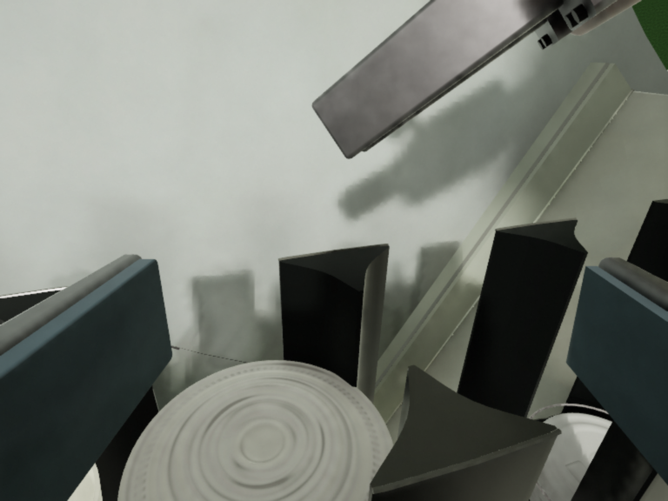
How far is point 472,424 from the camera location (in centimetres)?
10.2

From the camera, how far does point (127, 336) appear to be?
6.7cm

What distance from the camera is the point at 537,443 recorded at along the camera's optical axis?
0.098m

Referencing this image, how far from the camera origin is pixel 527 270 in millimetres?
204

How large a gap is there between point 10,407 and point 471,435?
9.2cm

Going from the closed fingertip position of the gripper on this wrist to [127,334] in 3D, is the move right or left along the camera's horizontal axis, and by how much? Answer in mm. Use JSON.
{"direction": "left", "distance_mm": 39}

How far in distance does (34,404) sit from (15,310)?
11.5cm

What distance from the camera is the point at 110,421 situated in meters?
0.062

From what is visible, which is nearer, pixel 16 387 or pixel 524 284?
pixel 16 387

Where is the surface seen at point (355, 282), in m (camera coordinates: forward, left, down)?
(0.158, -0.008, 0.012)

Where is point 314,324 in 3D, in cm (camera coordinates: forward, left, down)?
(17.9, 0.9, 3.2)

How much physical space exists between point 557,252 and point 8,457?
0.670 ft

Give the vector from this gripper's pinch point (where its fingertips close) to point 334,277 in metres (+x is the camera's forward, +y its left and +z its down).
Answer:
(0.082, 0.006, -0.001)

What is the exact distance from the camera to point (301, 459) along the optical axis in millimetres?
140

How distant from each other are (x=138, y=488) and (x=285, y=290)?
8.5 cm

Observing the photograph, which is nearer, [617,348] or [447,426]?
[617,348]

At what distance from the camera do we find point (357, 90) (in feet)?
0.434

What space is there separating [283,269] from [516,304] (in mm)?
126

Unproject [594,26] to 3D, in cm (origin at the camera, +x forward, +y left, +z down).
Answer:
(14.5, -9.2, -7.9)

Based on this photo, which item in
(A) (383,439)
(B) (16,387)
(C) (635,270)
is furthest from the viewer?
(A) (383,439)

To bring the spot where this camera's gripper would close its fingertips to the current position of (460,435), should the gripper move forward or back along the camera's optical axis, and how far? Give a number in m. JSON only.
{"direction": "forward", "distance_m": 0.021}

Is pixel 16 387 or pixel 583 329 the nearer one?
pixel 16 387

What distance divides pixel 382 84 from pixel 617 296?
9.3cm

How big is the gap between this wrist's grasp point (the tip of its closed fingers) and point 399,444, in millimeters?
40

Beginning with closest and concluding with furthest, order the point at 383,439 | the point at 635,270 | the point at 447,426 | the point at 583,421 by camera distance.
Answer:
the point at 635,270 < the point at 447,426 < the point at 383,439 < the point at 583,421

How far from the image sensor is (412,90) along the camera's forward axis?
0.127m

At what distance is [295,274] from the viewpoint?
170 millimetres
